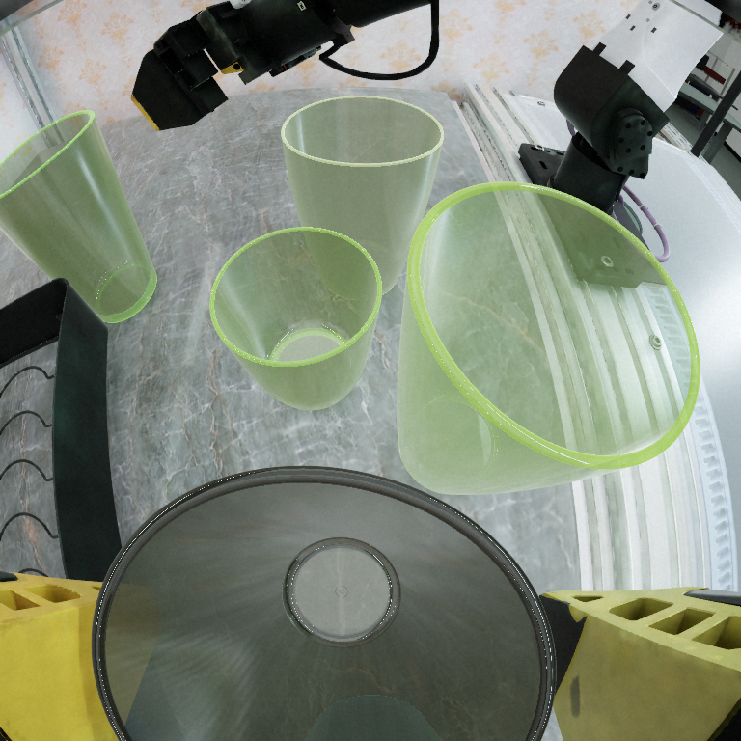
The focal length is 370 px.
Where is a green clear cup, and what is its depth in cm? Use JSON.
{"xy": [487, 356], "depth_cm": 17.4}
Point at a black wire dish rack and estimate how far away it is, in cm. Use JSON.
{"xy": [79, 552], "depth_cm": 11.0}
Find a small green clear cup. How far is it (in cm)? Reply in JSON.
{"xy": [320, 305], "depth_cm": 21.2}
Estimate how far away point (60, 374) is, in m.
0.137
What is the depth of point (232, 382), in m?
0.214
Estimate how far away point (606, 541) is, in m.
0.193
